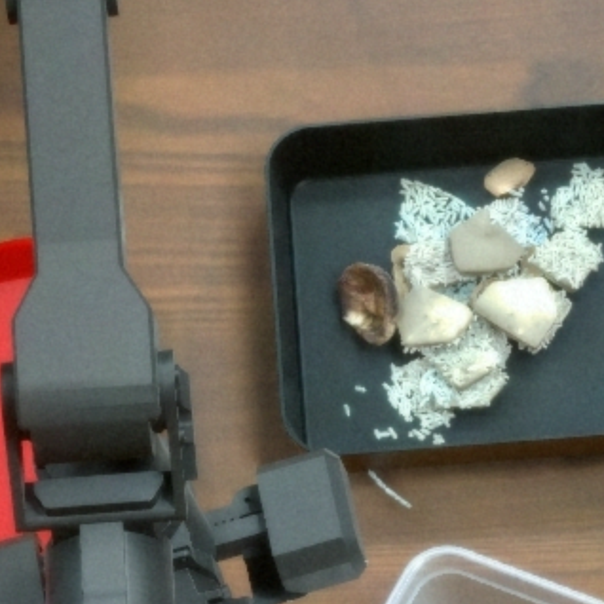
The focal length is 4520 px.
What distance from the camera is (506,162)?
2359 millimetres

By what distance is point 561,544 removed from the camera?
2.278 meters

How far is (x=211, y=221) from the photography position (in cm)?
236.4

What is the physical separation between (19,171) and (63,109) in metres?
0.418

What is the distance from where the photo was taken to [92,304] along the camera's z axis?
194.8 centimetres

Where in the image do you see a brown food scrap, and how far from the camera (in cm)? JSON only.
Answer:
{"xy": [367, 304], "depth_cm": 232.5}

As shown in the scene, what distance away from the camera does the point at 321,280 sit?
7.687ft

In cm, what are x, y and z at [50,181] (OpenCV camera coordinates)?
(-10.9, -5.2, 196.1)

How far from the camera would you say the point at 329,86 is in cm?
239.4

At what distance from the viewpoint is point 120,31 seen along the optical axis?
7.919 ft

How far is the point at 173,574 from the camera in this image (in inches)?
80.75

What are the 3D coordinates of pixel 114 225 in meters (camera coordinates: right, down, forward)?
(-0.081, -0.033, 1.958)

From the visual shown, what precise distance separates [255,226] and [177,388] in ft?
1.365

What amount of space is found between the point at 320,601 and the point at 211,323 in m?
0.164
